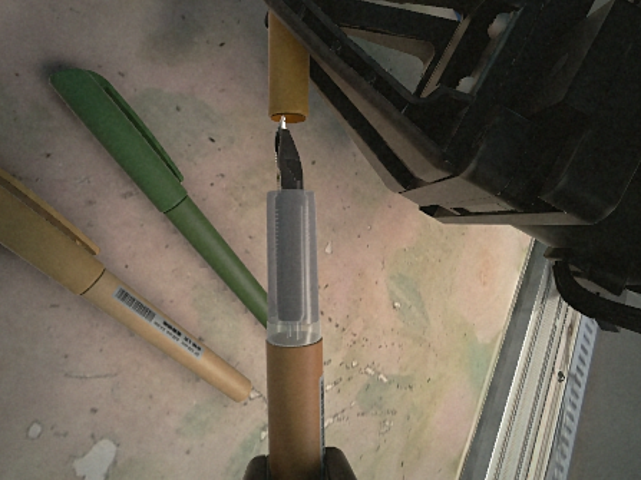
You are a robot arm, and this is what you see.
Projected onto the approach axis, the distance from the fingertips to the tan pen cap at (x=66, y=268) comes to 63 millimeters.
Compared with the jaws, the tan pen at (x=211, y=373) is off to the left.
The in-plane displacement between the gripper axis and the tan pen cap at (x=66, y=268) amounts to 71 millimeters to the left and 18 millimeters up.
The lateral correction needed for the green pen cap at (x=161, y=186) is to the left.
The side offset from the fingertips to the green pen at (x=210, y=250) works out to 30 millimeters to the left.
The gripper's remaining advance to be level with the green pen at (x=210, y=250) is 90 millimeters.
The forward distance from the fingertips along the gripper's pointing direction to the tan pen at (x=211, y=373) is 71 millimeters.
